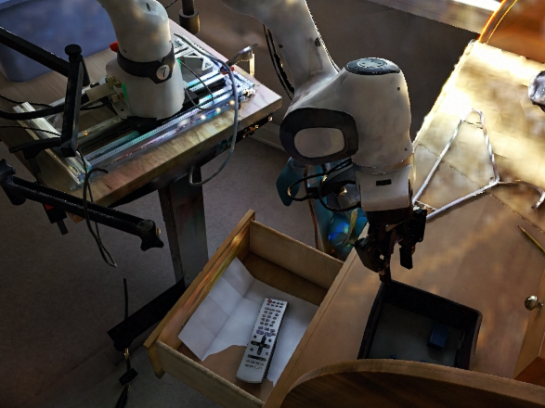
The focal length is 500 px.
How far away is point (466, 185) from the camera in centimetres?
107.4

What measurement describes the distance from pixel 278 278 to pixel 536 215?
0.551 m

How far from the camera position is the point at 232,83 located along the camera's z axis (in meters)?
1.228

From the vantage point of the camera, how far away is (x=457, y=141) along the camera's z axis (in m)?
1.171

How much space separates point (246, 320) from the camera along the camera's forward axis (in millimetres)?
1007

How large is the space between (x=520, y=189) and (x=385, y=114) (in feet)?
1.923

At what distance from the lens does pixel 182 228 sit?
4.540 feet

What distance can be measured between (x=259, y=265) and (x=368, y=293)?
0.981 feet

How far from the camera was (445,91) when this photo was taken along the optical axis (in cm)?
130.3

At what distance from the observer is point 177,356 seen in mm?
845

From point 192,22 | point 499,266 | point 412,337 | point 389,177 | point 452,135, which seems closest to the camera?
point 389,177

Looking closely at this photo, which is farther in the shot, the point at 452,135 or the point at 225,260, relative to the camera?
the point at 452,135

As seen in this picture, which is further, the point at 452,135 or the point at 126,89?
the point at 452,135

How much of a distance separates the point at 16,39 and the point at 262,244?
62.5 cm

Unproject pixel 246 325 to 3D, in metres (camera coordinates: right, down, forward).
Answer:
(-0.053, 0.249, 0.998)

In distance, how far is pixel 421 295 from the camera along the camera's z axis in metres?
0.833

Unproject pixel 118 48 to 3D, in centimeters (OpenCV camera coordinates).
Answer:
(-32.8, -33.0, 106.8)
